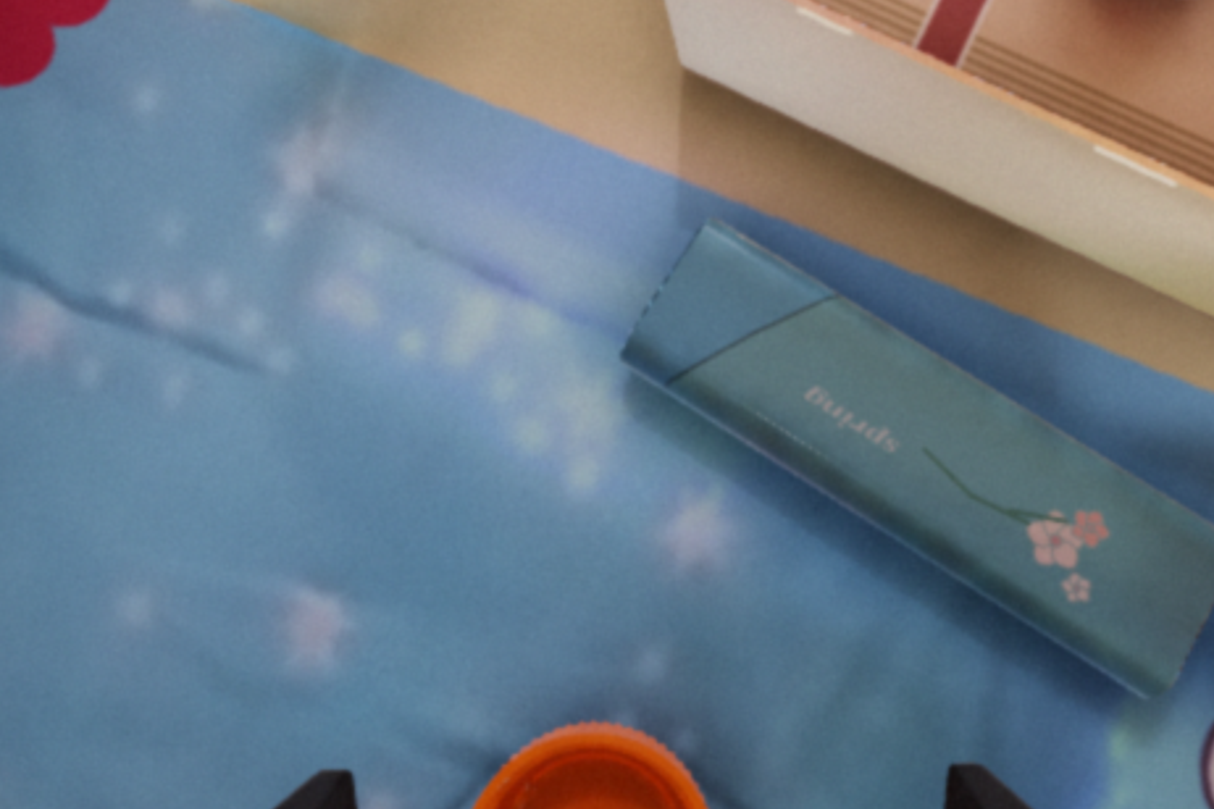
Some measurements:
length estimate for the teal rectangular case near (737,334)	0.081 m.
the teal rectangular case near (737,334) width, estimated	0.024 m.
